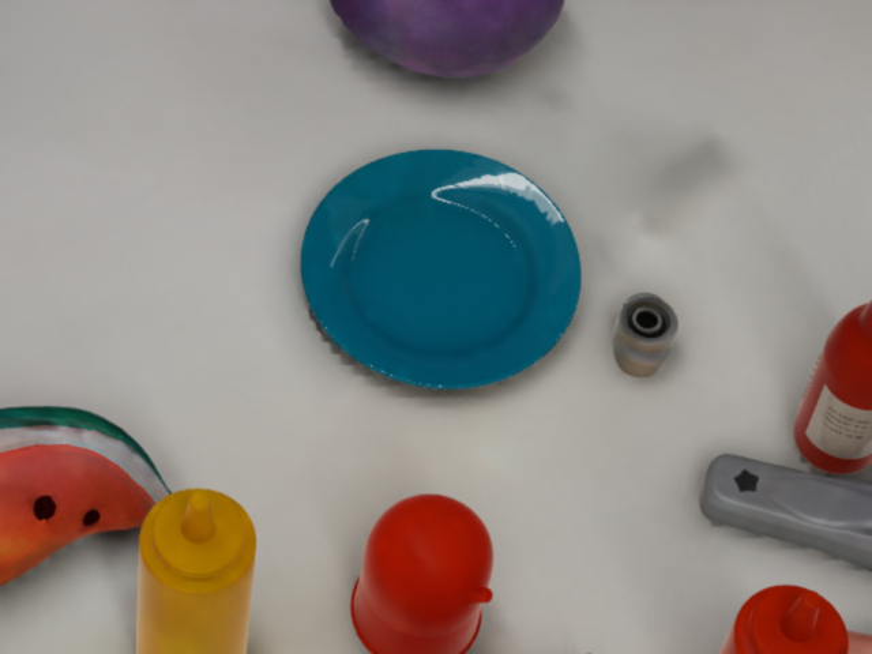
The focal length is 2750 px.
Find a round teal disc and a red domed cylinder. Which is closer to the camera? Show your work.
Round teal disc: pixel (480, 233), depth ≈ 98.7 cm
Red domed cylinder: pixel (433, 549), depth ≈ 85.5 cm
Depths: 85.5 < 98.7
Answer: red domed cylinder
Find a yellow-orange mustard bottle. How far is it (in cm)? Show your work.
Location: (176, 587)
Opposite edges: (137, 570), (253, 573)
Size in pixels = √((253 − 137)² + (573 − 570)²) = 116 px
True size ≈ 3.5 cm
Distance = focal length × true size / size in pixels = 2750 × 3.5 / 116 = 83.0 cm
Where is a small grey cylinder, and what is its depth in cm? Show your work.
Location: (649, 323)
Opposite edges: (625, 373), (660, 297)
Size in pixels = √((660 − 625)² + (373 − 297)²) = 84 px
True size ≈ 2.9 cm
Distance = focal length × true size / size in pixels = 2750 × 2.9 / 84 = 94.9 cm
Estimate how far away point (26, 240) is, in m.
0.97
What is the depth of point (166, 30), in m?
1.02
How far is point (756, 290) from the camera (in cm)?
98.9
